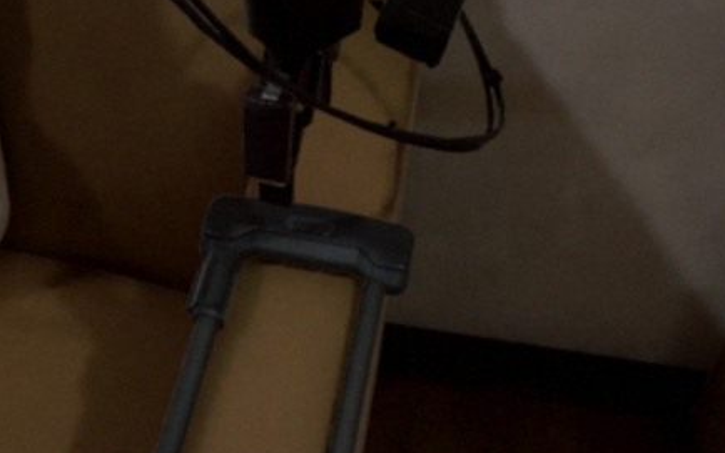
Query: From where this photo was taken, how far away is pixel (117, 447)? (Unit: cm)
Result: About 100.2 cm from the camera.
Query: I need the actual distance from pixel (266, 116) to pixel (141, 408), not the on-screen one. (Unit: cm)
Result: Around 42.4 cm.
Query: From the camera, how far is pixel (69, 390)? (Unit: cm)
Result: The depth is 103.0 cm.
Query: Report the depth value at pixel (4, 204). (Unit: cm)
Result: About 107.5 cm.
Query: How far does pixel (266, 116) lie from the point of view of this shot? (Unit: cm)
Result: I'd estimate 69.0 cm.
Query: Pixel (353, 425) and pixel (141, 408): which of them is farther from the lens?
Result: Pixel (141, 408) is more distant.
Query: Would pixel (35, 385) be more than 55 cm from the camera in this shot? (Y/N)
Result: Y
Query: If you measured straight from pixel (35, 385) to pixel (4, 204) with a ruler, what would you get? (Unit: cm)
Result: Around 16.4 cm.
